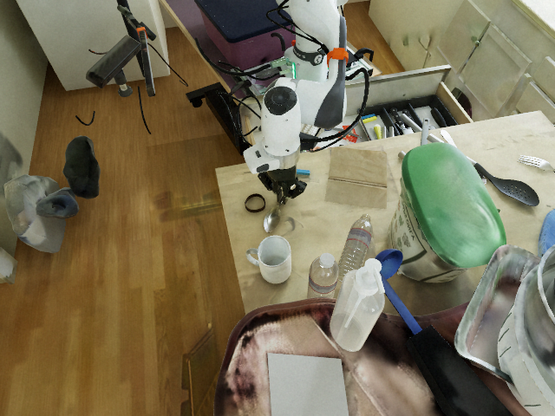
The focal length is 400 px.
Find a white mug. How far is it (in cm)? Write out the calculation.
Location: (267, 256)
Edge pixels: (261, 242), (289, 275)
Apparent size = sqrt((289 - 261)^2 + (275 - 242)^2) = 43 px
True size: about 10.6 cm
Distance = focal length * true size / apparent size = 400 * 10.6 / 43 = 98.6 cm
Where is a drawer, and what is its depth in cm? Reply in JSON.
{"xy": [414, 88], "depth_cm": 154.9}
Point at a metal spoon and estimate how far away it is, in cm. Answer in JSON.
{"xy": [271, 219], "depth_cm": 107.6}
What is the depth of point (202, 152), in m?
2.447
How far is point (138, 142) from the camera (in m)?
2.507
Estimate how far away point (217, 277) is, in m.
1.967
